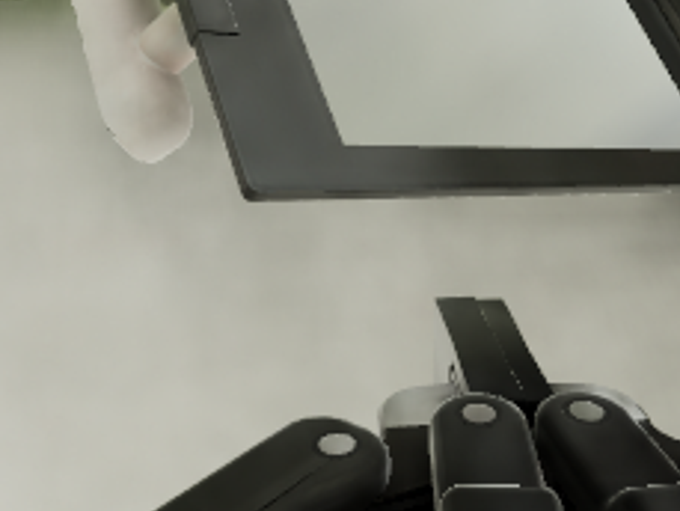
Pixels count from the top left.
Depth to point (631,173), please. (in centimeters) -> 25.1 centimeters
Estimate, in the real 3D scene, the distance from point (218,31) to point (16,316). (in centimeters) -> 9.2 centimeters
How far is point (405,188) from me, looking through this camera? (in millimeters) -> 212 millimeters
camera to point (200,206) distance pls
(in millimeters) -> 276 millimeters
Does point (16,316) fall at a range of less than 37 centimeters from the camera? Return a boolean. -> true
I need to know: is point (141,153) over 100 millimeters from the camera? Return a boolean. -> true
